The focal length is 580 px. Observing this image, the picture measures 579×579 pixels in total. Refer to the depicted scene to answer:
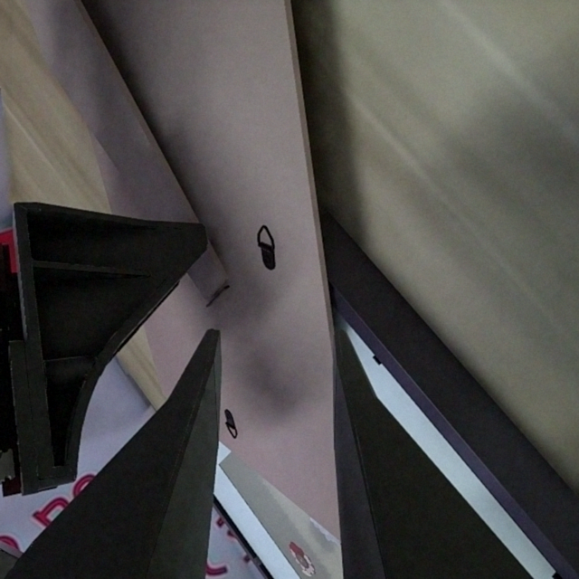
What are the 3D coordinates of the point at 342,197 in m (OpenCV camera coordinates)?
(0.021, -0.037, 0.232)

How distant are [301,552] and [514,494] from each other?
8.56 inches

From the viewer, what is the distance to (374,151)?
0.686ft

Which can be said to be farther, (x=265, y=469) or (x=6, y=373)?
(x=265, y=469)

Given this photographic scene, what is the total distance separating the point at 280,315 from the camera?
0.252m

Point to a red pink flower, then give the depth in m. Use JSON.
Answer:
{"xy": [300, 557], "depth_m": 0.386}

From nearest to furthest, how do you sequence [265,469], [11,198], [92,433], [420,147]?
[420,147]
[265,469]
[92,433]
[11,198]

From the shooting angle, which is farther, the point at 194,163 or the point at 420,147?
the point at 194,163

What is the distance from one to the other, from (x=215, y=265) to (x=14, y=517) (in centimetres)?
34.1

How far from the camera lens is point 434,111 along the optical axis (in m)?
0.184

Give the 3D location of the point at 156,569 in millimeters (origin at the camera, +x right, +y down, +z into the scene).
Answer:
(-20, 41, 85)

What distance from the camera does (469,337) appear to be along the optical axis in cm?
21.6

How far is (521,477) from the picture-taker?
0.207m

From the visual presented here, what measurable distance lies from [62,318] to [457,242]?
5.81 inches

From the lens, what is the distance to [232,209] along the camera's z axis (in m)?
0.250

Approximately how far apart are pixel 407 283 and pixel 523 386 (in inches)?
2.22

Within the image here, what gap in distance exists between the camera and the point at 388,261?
229 mm

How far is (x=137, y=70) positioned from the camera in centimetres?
27.4
